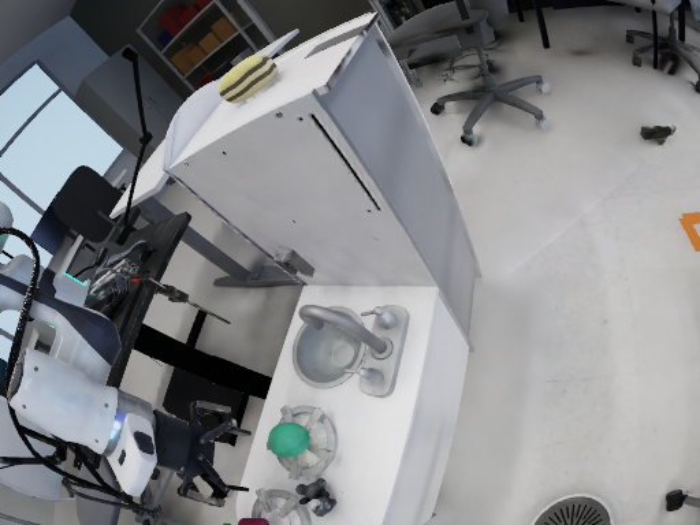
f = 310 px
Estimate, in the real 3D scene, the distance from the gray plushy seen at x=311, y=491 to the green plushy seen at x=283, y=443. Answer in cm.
about 9.2 cm
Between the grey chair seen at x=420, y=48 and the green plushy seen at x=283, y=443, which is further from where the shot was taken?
the grey chair
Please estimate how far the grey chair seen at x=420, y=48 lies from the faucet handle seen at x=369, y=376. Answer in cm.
about 115.4 cm
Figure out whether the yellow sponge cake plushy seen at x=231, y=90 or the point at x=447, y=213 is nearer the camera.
the yellow sponge cake plushy seen at x=231, y=90
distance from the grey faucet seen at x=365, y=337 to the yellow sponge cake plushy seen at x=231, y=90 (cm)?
about 38.9 cm
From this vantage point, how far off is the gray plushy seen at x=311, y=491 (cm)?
about 39.5 cm
